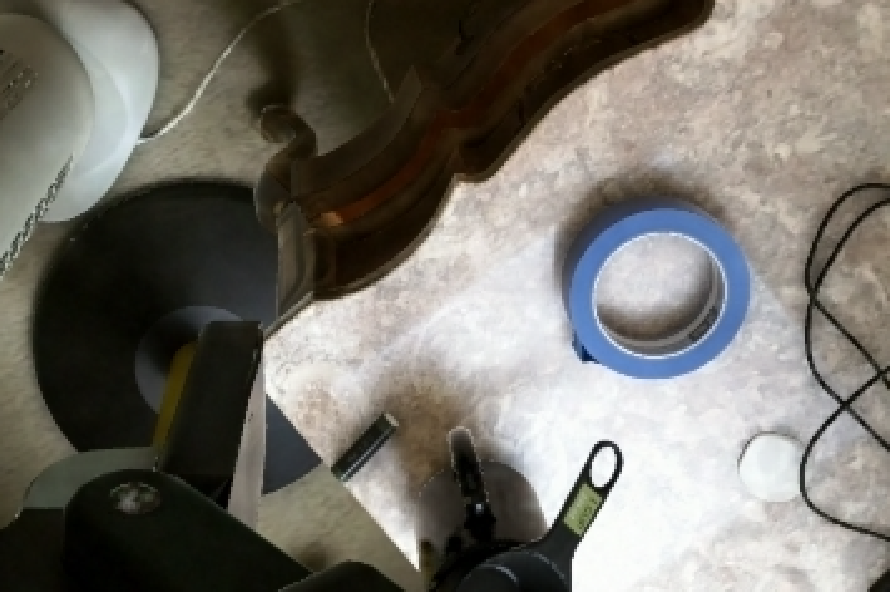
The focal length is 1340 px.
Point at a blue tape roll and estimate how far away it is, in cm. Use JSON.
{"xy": [605, 347], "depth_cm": 79.6}
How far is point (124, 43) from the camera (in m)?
1.290
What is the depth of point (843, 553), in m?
0.869
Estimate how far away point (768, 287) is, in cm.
81.8
